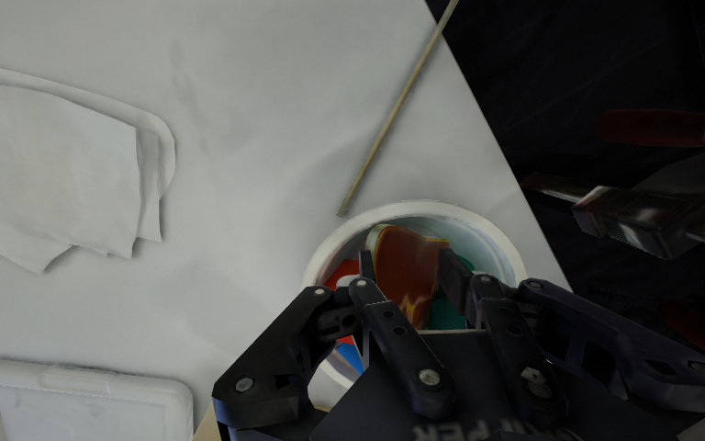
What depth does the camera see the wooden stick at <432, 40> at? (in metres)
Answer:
Approximately 0.188m.
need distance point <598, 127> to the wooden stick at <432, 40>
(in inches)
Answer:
Approximately 6.1in.
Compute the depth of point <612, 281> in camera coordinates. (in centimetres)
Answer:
110.9cm, roughly.
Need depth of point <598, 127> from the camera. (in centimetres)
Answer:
22.6cm from the camera.
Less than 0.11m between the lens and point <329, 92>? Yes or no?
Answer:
no
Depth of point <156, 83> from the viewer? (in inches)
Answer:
Maybe 7.8in.
